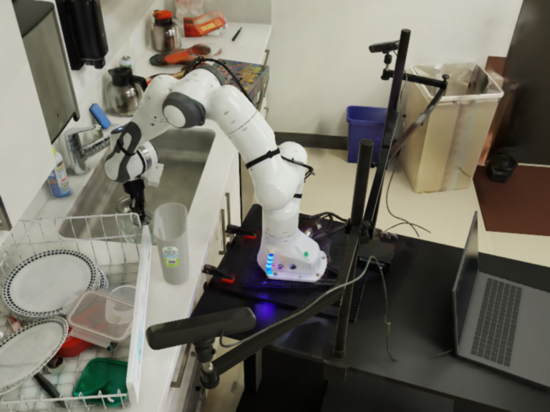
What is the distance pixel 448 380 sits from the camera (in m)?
1.559

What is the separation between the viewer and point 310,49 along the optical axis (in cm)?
339.1

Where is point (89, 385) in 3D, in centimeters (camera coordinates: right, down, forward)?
(-48.2, 46.5, 147.9)

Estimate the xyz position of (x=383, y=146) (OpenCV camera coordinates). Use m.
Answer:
(0.293, -0.160, 1.541)

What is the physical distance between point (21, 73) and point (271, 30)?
2.282m

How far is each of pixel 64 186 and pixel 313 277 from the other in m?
0.965

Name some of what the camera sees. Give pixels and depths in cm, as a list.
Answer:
- faucet (78, 164): 215.0 cm
- white plates (49, 332): 151.6 cm
- white wire dish rack (139, 327): 148.5 cm
- clear plastic food container (109, 319): 157.6 cm
- laptop (514, 345): 162.7 cm

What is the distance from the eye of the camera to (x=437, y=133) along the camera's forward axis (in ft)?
10.471

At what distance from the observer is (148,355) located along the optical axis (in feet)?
5.123

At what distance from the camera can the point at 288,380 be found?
2355mm

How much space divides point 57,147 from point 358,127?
193.3 centimetres

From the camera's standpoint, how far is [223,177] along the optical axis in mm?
2185

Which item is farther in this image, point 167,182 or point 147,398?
point 167,182

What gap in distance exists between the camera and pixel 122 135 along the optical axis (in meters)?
1.689

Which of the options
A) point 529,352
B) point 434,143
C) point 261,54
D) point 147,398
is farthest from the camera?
point 434,143

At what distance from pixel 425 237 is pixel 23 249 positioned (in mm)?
2109

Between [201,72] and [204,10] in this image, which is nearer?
[201,72]

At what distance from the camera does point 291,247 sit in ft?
5.670
